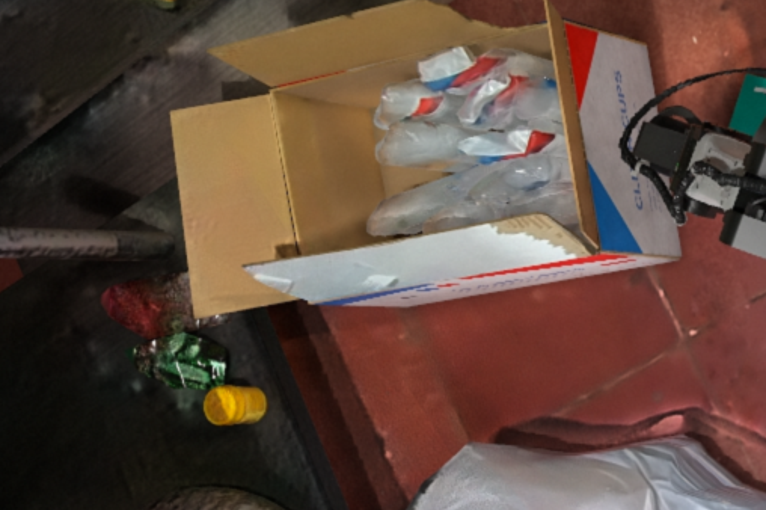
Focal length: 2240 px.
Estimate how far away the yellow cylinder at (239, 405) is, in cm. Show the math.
Actual size ≈ 7.6 cm
Edge pixels: (203, 405), (268, 405)
Apparent size = 268 - 203 = 65 px
Depth = focal length · actual size / apparent size = 2240 · 7.6 / 65 = 261.9 cm
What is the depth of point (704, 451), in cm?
243.2
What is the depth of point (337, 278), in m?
2.417
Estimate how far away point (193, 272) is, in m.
2.546
